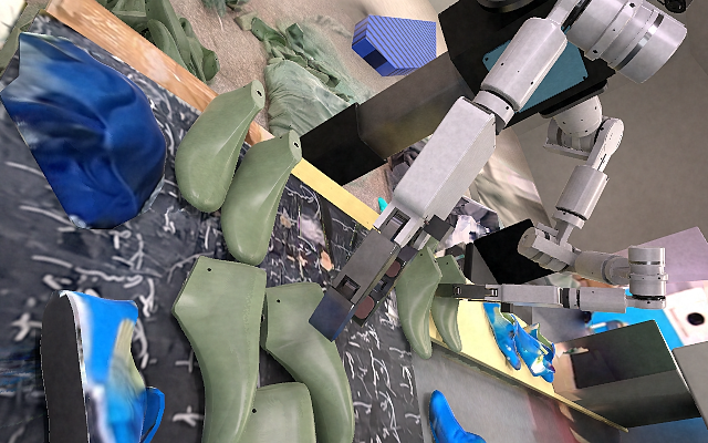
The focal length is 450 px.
Q1. Compare the depth of pixel (573, 61) and pixel (139, 171); which is closer to the camera?
A1. pixel (139, 171)

Q2. How far is the blue shoe near (76, 375) from me, looking through this camera? Measure in meters.
A2. 0.343

Q3. Report the depth value at the blue cloth near (112, 127). Measure in meters.
A3. 0.495

Q4. Would you say pixel (253, 389) sits under 1 m away from the camera?
A4. yes

